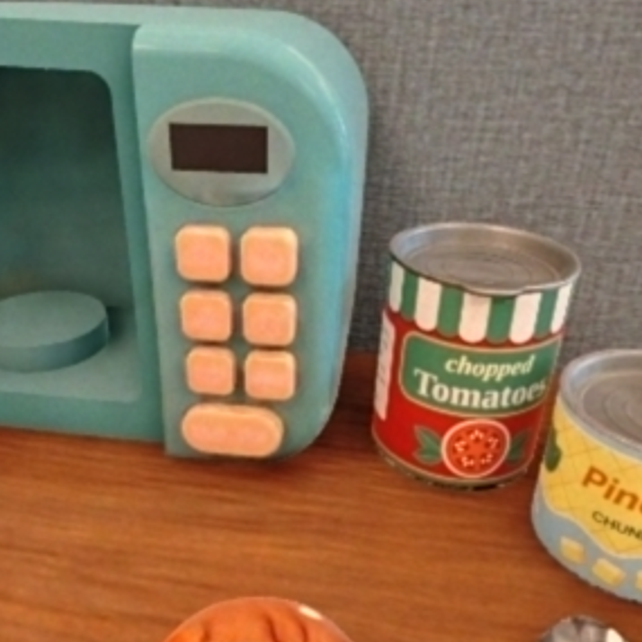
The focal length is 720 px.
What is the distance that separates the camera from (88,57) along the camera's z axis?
22.7 cm

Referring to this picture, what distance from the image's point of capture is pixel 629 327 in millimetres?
349

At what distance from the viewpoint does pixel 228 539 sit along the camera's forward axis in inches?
9.54

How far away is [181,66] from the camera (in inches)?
8.39

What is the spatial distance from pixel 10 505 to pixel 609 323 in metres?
0.28

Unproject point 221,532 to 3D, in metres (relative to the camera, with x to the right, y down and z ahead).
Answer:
(-0.035, 0.074, 0.245)

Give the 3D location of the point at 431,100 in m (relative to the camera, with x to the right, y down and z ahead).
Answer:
(0.046, -0.093, 0.318)

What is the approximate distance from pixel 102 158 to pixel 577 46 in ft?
0.68

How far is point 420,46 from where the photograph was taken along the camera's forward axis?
310mm

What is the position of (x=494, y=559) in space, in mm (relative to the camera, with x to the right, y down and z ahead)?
(57, 81, 240)

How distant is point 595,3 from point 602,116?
0.04 metres

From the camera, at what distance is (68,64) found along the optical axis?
0.748ft

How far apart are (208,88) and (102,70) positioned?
0.128 feet

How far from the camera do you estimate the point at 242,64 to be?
21.1cm

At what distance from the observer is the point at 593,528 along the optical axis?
225 mm

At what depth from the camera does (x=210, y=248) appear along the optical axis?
23.1 cm

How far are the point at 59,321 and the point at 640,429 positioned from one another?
23.7cm
